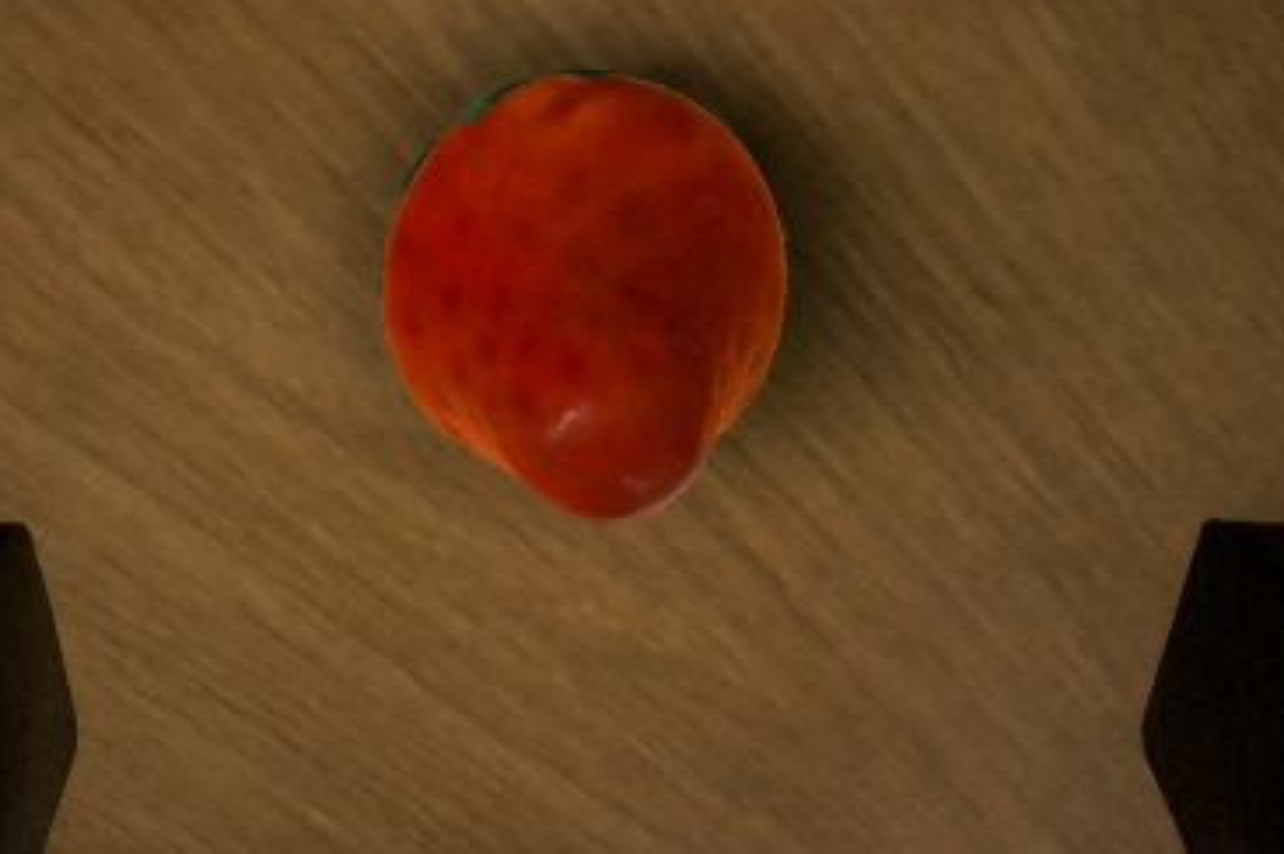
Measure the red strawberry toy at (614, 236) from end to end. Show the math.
Actual size ≈ 4.2 cm
Edges: (465, 446), (708, 105)
Apparent size = √((708 − 465)² + (446 − 105)²) = 419 px
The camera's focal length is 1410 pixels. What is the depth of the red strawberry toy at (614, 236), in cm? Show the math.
Distance = focal length × actual size / apparent size = 1410 × 4.2 / 419 = 14.1 cm
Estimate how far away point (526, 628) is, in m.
0.199
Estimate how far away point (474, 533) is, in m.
0.190
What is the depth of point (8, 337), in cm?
17.4
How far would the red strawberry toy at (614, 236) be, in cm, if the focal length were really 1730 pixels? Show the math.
Distance = focal length × actual size / apparent size = 1730 × 4.2 / 419 = 17.3 cm
